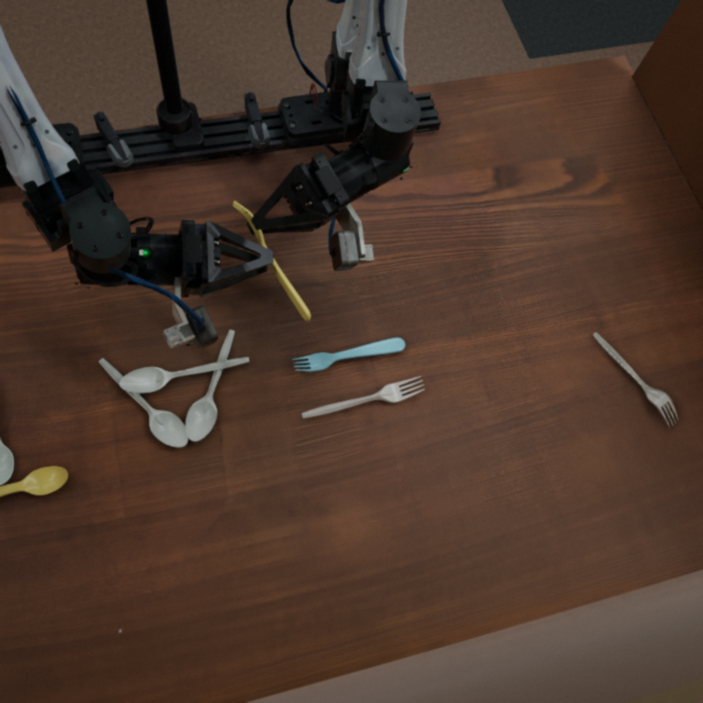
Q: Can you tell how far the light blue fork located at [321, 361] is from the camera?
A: Approx. 101.8 cm
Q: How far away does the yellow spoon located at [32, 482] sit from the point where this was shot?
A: Approx. 90.8 cm
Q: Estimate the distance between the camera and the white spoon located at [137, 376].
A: Approx. 97.6 cm
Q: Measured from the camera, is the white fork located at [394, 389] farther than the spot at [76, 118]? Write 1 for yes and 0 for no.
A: 0
